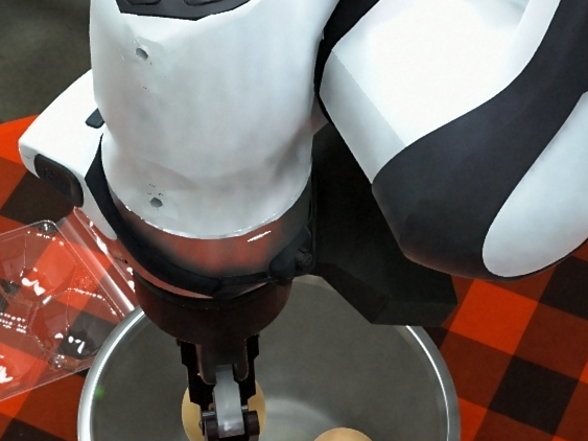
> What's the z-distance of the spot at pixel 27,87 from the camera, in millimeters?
2094 mm.
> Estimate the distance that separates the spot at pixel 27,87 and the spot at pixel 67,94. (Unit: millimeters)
1337 mm.
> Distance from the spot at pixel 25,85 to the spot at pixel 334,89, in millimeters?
1464 mm.
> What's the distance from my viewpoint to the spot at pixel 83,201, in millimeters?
758 mm.
